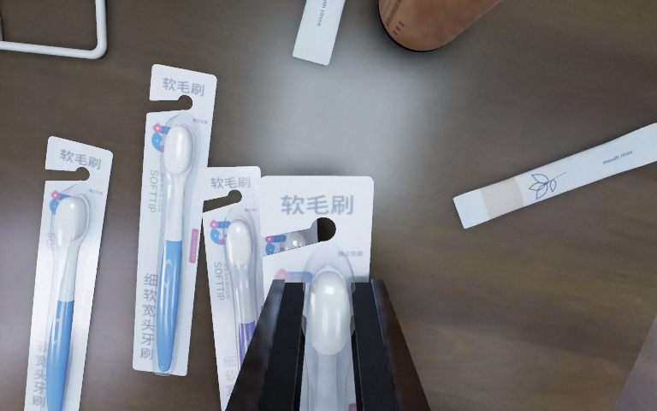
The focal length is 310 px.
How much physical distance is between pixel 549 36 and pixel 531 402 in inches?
10.93

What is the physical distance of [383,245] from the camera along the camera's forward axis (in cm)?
22.9

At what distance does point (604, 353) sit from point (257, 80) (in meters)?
0.336

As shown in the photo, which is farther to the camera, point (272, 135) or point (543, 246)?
point (543, 246)

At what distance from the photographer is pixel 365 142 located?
0.214 metres

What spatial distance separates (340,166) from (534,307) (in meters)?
0.185

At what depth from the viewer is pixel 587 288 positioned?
0.239m

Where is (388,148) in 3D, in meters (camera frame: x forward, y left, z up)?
(0.215, -0.041, 0.039)

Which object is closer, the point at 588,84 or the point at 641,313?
the point at 588,84

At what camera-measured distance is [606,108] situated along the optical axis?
8.36 inches

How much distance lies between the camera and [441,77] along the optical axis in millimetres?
206

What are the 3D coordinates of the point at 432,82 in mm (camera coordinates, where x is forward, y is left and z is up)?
(207, -68, 81)

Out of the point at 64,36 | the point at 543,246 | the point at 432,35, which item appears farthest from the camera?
the point at 543,246

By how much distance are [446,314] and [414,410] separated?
0.188 m

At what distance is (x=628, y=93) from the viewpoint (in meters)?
0.211

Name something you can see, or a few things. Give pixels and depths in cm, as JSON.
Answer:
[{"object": "white wire rack", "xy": [101, 26], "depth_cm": 19.2}, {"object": "white strip packet", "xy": [307, 42], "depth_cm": 19.8}, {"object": "toothbrush packet", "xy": [176, 134], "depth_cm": 19.2}]

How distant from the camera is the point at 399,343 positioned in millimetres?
89

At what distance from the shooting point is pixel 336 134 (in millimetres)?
212
